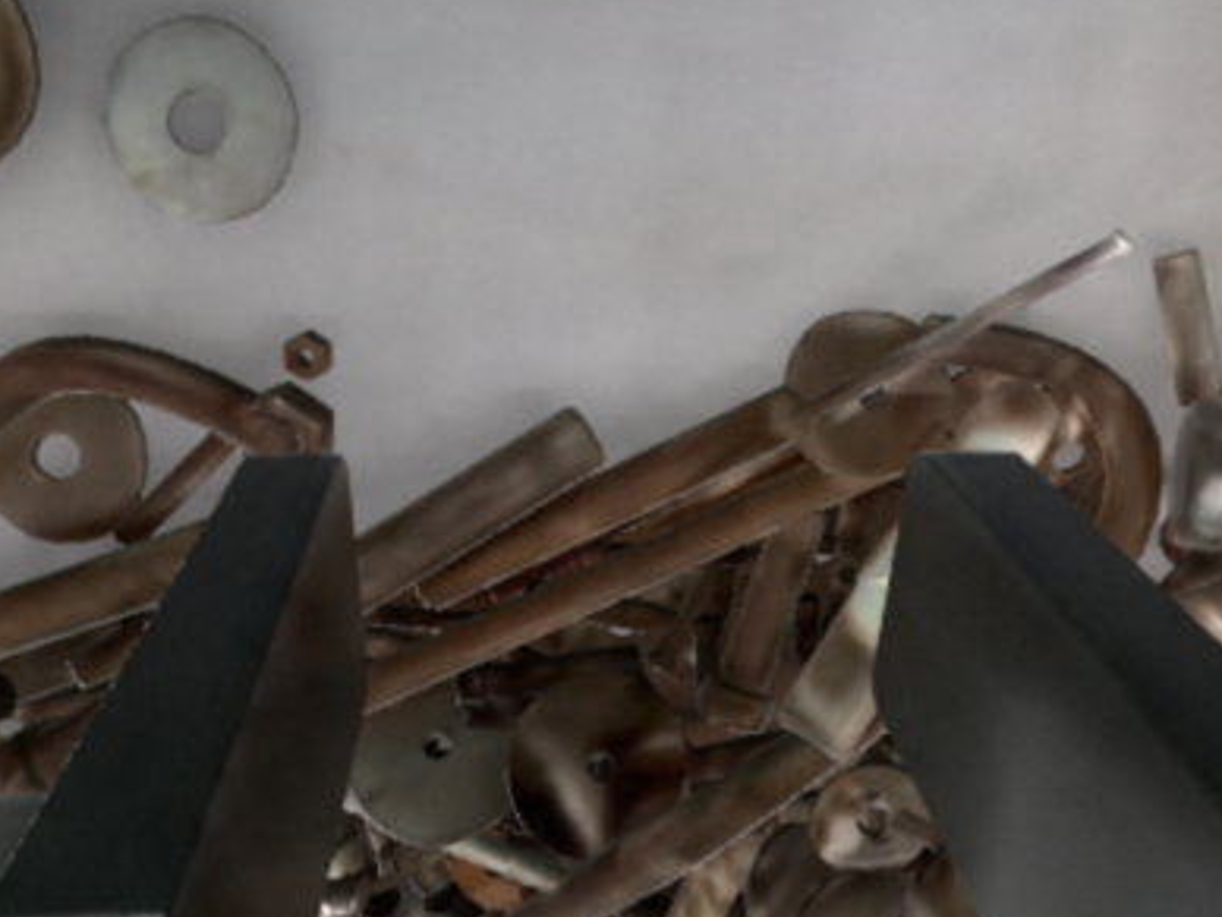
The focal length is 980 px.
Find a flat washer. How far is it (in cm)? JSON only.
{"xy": [250, 77], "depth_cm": 13.6}
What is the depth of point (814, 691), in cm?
13.1
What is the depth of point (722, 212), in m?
0.145
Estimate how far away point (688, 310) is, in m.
0.148
